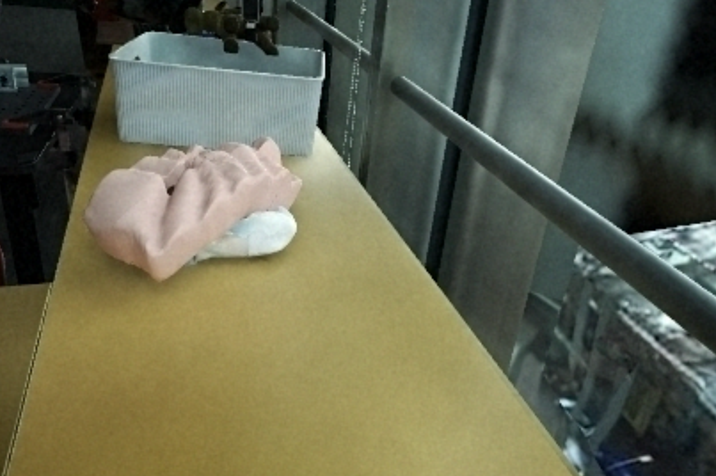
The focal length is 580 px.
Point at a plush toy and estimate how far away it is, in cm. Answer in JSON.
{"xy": [226, 25], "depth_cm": 106.0}
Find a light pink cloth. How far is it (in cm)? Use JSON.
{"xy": [148, 226], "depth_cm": 63.9}
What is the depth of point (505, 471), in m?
0.52
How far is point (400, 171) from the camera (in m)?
1.17
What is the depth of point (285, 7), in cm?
191.1
